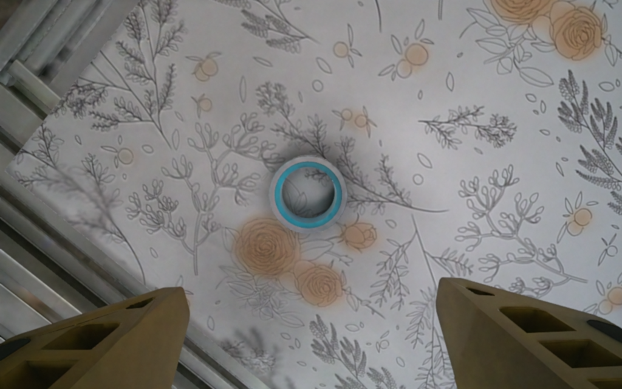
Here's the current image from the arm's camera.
Does the point at [534, 30] fall at a range of less than 3.8 in from the camera? Answer yes or no.
No.
Report the depth value at the point at [533, 102]. Answer in inches.
6.6
distance camera the point at [198, 351]
Answer in inches.
8.6
Along the viewing direction, how far away is the point at [208, 191] (inches)?
6.9
What's the depth to the point at [391, 24] (inches)?
6.4
The point at [438, 229] — depth (inches)?
7.0
Need depth of the point at [293, 327] from the camera. Answer in inches.
7.4
